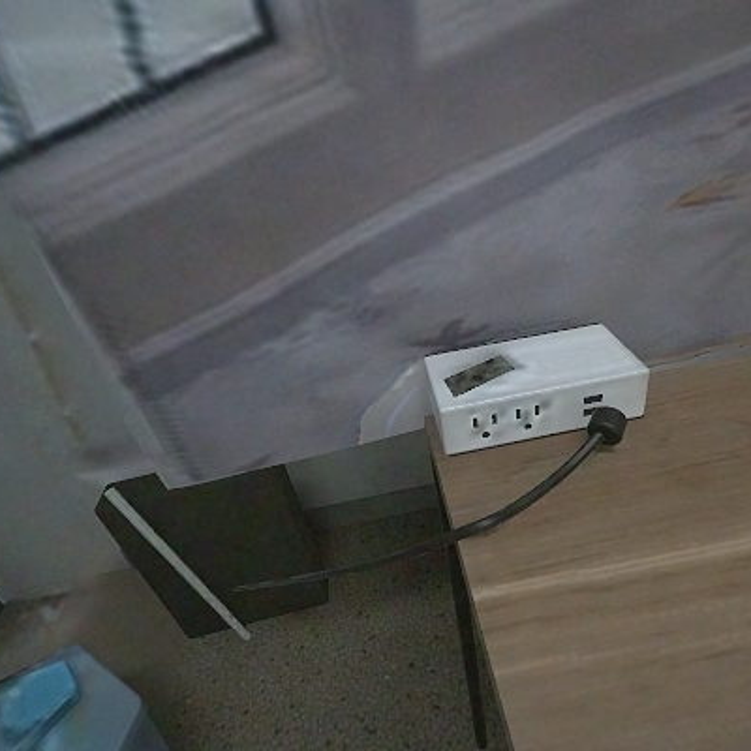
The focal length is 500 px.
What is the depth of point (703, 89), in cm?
30.8
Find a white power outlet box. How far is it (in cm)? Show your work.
Location: (543, 395)
Edges: (431, 407), (643, 364)
Size in the image = sqrt((643 - 431)^2 + (407 - 364)^2) = 216 px
Real size: about 14.3 cm
Depth = focal length * real size / size in the image = 500 * 14.3 / 216 = 33.1 cm
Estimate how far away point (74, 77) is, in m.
0.247
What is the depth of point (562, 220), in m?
0.341
